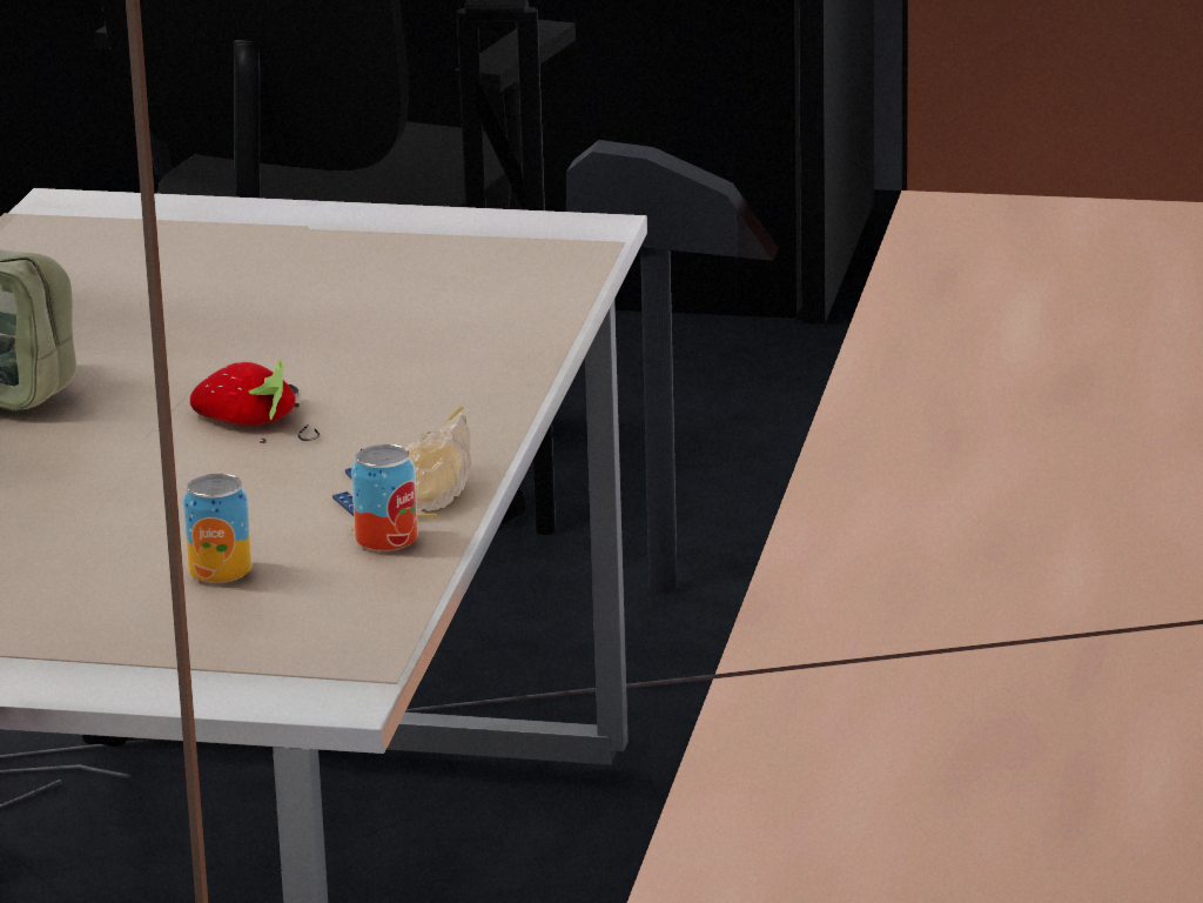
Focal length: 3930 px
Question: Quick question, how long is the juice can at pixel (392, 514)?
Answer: Around 0.11 m long.

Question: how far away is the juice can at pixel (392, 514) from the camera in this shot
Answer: Approximately 3.79 m.

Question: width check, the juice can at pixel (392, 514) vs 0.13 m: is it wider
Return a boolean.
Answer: false

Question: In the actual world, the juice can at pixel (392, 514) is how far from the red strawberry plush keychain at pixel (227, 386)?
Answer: Approximately 0.38 m.

